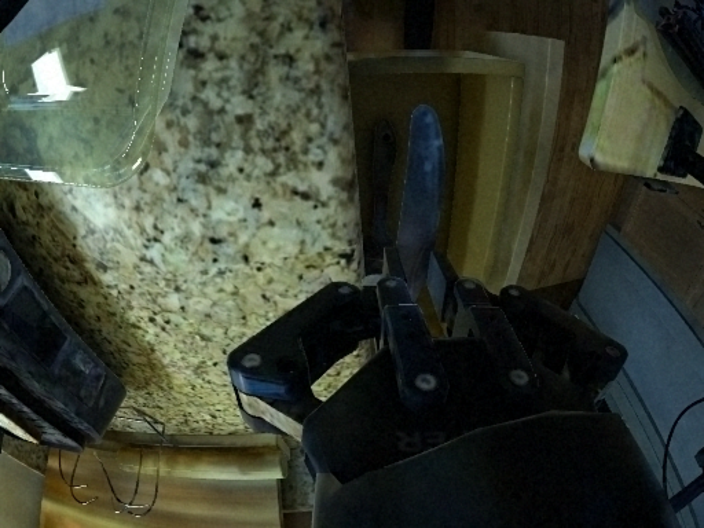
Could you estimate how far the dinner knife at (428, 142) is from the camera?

13.4 cm

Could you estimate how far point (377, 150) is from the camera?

33.7 cm

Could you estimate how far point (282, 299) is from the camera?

23.0 cm

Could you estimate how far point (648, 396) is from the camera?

114.6 cm

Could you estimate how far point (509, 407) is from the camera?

7.0 cm

